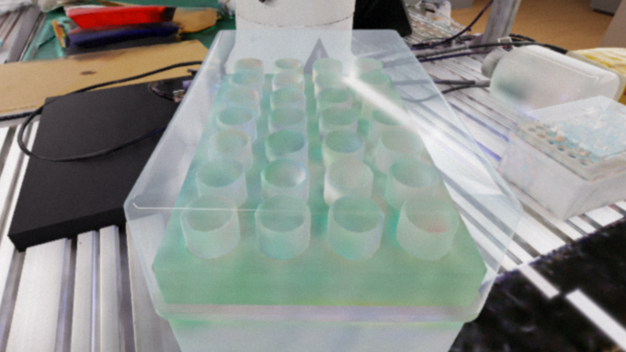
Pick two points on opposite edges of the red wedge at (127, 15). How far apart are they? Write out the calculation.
Physical span: about 22.4 cm
Opposite edges: (70, 18), (174, 14)
Span in pixels = sqrt((174 - 70)^2 + (18 - 14)^2) = 104 px
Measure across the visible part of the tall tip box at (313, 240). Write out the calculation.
Physical span: about 8.9 cm
Opposite edges: (152, 152), (464, 323)
Span in pixels = sqrt((464 - 152)^2 + (323 - 152)^2) = 356 px
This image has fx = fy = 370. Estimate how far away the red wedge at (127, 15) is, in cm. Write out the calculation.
Distance from the camera = focal length * physical span / span in pixels = 370 * 22.4 / 104 = 79.7 cm
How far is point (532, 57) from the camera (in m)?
0.46
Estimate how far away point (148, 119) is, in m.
0.45
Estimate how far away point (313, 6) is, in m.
0.29
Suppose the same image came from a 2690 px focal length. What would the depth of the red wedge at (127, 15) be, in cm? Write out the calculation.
Distance from the camera = focal length * physical span / span in pixels = 2690 * 22.4 / 104 = 579.4 cm
